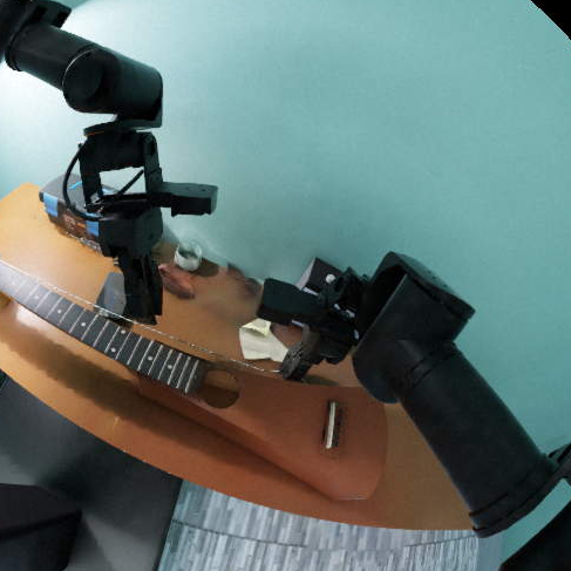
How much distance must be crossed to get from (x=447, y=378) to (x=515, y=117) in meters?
0.434

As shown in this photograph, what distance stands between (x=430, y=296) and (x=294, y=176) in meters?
0.342

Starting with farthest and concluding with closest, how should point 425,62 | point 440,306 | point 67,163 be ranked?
point 67,163 → point 425,62 → point 440,306

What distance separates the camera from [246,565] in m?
0.636

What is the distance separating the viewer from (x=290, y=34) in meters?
0.305

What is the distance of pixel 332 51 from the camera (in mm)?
314

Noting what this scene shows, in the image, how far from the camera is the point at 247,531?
2.393 ft

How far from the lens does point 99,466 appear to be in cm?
47.2

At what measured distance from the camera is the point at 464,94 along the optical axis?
0.304 m

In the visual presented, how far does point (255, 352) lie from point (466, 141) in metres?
0.535

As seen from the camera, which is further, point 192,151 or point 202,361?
point 192,151

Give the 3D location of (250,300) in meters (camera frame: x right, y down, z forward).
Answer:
(-0.076, 0.033, 0.610)

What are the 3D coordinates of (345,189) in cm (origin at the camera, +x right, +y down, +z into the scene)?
(10.5, -16.9, 47.1)

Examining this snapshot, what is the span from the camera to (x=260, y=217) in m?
0.546

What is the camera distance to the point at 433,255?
0.513 m

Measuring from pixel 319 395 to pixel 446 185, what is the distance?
41.4 cm

